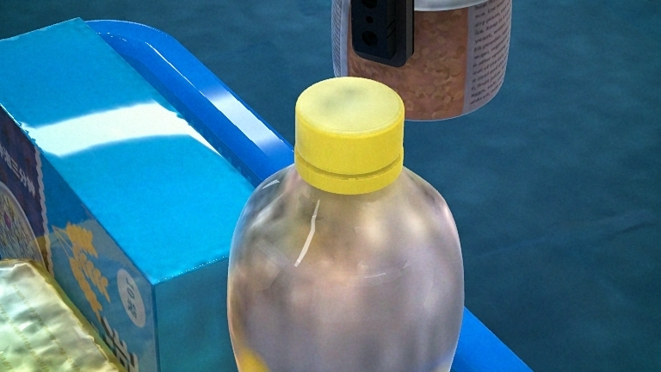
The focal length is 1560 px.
Let me know the depth of pixel (406, 113).
Options: 246.4 cm | 94.7 cm | 58.7 cm | 152.8 cm
58.7 cm
Let me know the depth of pixel (273, 199).
Options: 72.9 cm | 122.6 cm | 43.4 cm
43.4 cm
Let me know the depth of pixel (262, 194).
Options: 411.8 cm | 195.5 cm | 92.8 cm | 44.1 cm
44.1 cm
